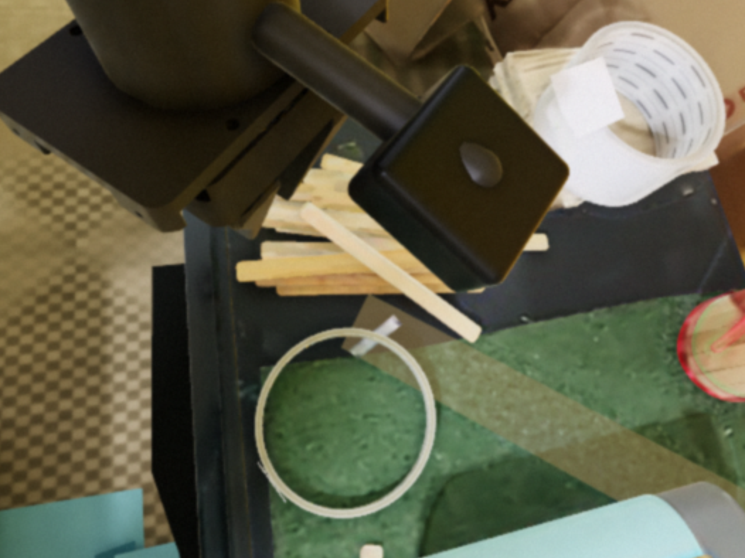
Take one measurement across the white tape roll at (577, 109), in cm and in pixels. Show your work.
Physical span ~ 9.4 cm
Opposite edges: (585, 44), (670, 181)
Apparent span = sqrt((670 - 585)**2 + (181 - 44)**2) = 161 px
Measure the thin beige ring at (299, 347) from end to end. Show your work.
Physical span ~ 9.5 cm
Opposite edges: (345, 328), (345, 517)
Apparent span = 517 - 328 = 189 px
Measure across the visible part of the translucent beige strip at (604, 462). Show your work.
Physical span ~ 4.0 cm
Opposite edges: (592, 486), (623, 426)
Apparent span = sqrt((623 - 592)**2 + (486 - 426)**2) = 68 px
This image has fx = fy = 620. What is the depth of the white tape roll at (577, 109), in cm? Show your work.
Depth = focal length * physical span / apparent span = 620 * 9.4 / 161 = 36.2 cm
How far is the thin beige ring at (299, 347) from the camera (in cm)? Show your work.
Depth = focal length * physical span / apparent span = 620 * 9.5 / 189 = 31.2 cm
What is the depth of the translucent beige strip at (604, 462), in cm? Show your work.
Depth = focal length * physical span / apparent span = 620 * 4.0 / 68 = 36.5 cm
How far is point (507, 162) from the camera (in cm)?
15.3
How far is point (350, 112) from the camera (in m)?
0.15
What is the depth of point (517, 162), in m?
0.15
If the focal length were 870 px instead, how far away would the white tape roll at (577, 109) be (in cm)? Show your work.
Depth = focal length * physical span / apparent span = 870 * 9.4 / 161 = 50.8 cm
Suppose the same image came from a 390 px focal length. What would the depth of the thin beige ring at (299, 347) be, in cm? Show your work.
Depth = focal length * physical span / apparent span = 390 * 9.5 / 189 = 19.6 cm
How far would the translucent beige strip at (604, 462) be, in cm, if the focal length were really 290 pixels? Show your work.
Depth = focal length * physical span / apparent span = 290 * 4.0 / 68 = 17.1 cm
